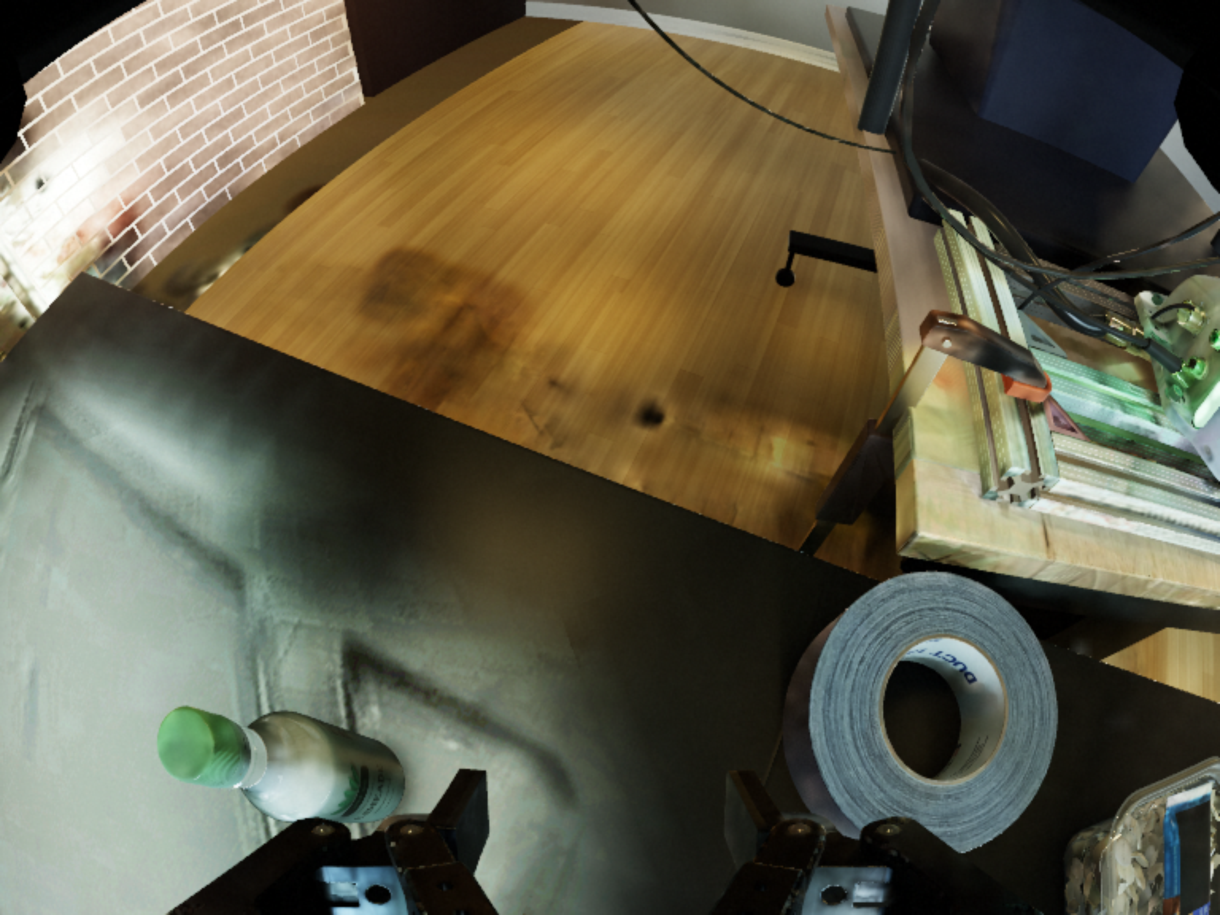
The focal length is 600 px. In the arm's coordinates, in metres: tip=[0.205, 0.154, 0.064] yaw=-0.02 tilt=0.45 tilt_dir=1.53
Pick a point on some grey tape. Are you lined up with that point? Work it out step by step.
Grey tape: at (958, 625)
Where the gripper would land: (605, 796)
Offset right in the image ~ 0.190 m
Offset up in the image ~ 0.072 m
Image right, in the arm's axes = (cos(yaw), sin(yaw)) = (cos(-0.02), sin(-0.02)) = (1.000, -0.020)
Image up, in the arm's axes = (-sin(yaw), cos(yaw)) = (0.020, 1.000)
Move = offset right * image right + offset up * image up = 0.190 * (1.000, -0.020) + 0.072 * (0.020, 1.000) = (0.191, 0.068) m
Goal = tip + move = (0.205, 0.154) + (0.191, 0.068) = (0.396, 0.222) m
Length of the move = sqrt(0.191**2 + 0.068**2) = 0.203 m
Lined up (within 0.02 m)? 0.203 >= 0.02, so no
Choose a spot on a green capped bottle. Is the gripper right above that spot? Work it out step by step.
Green capped bottle: at (320, 763)
Where the gripper would land: (605, 796)
Offset right in the image ~ -0.110 m
Offset up in the image ~ 0.003 m
Image right, in the arm's axes = (cos(yaw), sin(yaw)) = (cos(-0.02), sin(-0.02)) = (1.000, -0.020)
Image up, in the arm's axes = (-sin(yaw), cos(yaw)) = (0.020, 1.000)
Move = offset right * image right + offset up * image up = -0.110 * (1.000, -0.020) + 0.003 * (0.020, 1.000) = (-0.110, 0.005) m
Goal = tip + move = (0.205, 0.154) + (-0.110, 0.005) = (0.095, 0.159) m
Length of the move = sqrt((-0.110)**2 + 0.005**2) = 0.110 m
Lined up (within 0.02 m)? 0.110 >= 0.02, so no
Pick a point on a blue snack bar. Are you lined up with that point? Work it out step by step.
Blue snack bar: at (1179, 810)
Where the gripper would land: (605, 796)
Offset right in the image ~ 0.314 m
Offset up in the image ~ -0.069 m
Image right, in the arm's axes = (cos(yaw), sin(yaw)) = (cos(-0.02), sin(-0.02)) = (1.000, -0.020)
Image up, in the arm's axes = (-sin(yaw), cos(yaw)) = (0.020, 1.000)
Move = offset right * image right + offset up * image up = 0.314 * (1.000, -0.020) + (-0.069) * (0.020, 1.000) = (0.313, -0.075) m
Goal = tip + move = (0.205, 0.154) + (0.313, -0.075) = (0.518, 0.079) m
Length of the move = sqrt(0.313**2 + (-0.075)**2) = 0.322 m
Lined up (within 0.02 m)? 0.322 >= 0.02, so no
